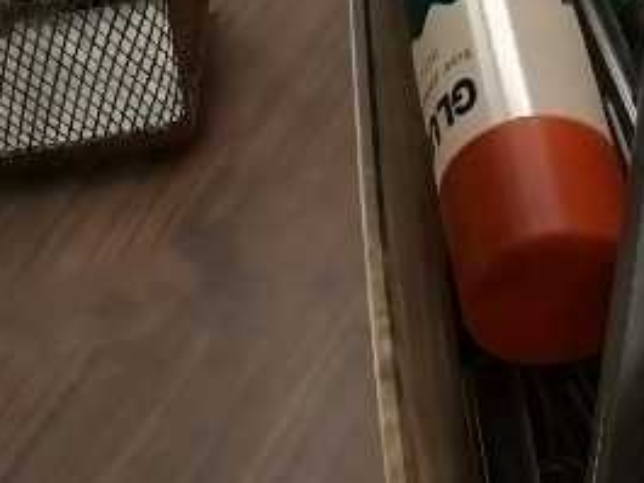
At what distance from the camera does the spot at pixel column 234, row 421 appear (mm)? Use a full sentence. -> Looking through the camera, the spot at pixel column 234, row 421 is about 319 millimetres away.
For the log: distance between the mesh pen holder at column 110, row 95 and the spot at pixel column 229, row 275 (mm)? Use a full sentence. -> The straight-line distance between the mesh pen holder at column 110, row 95 and the spot at pixel column 229, row 275 is 75 millimetres.
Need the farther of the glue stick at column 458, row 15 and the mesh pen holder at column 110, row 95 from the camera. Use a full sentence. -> Ranking the glue stick at column 458, row 15 and the mesh pen holder at column 110, row 95 by depth, the farther comes out as the mesh pen holder.
